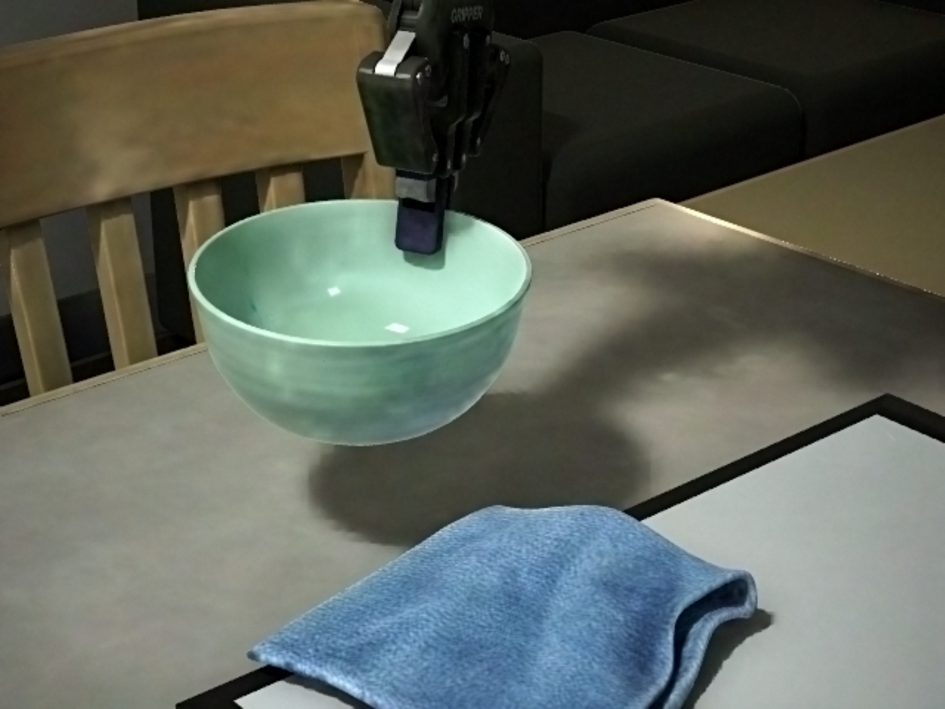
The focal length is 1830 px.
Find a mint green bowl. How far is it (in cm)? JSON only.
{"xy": [377, 372], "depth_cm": 74.6}
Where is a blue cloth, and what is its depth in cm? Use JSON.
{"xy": [523, 603], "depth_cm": 72.1}
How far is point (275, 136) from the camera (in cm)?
119.0
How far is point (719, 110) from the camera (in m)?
2.57
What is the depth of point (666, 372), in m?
1.01
